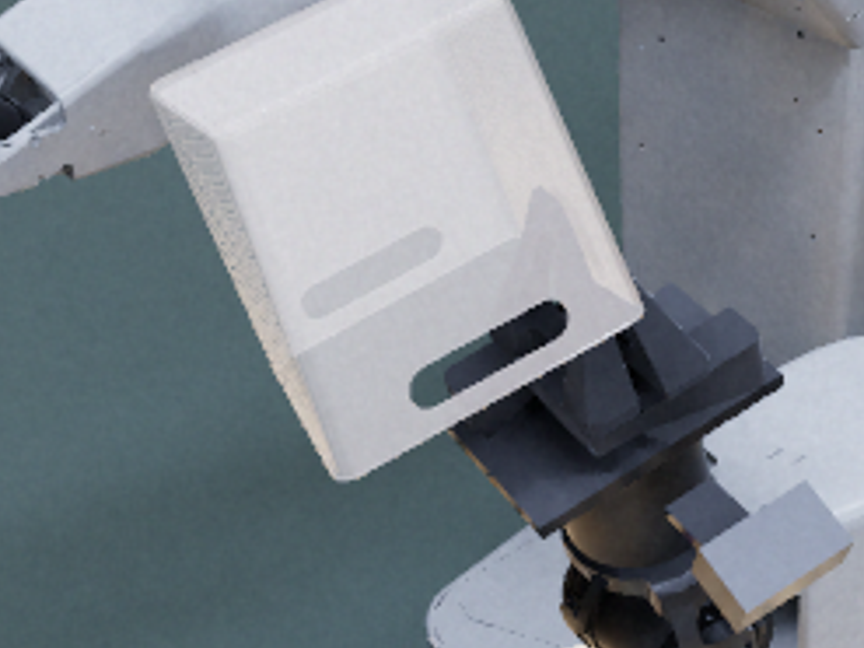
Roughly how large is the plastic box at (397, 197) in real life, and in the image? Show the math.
Actual span ≈ 13.9 cm
Edge pixels: (308, 7), (494, 402)
Apparent span = √((494 - 308)² + (402 - 7)²) = 437 px
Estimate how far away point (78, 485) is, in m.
2.031
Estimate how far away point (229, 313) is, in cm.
224.6
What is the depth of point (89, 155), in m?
1.062
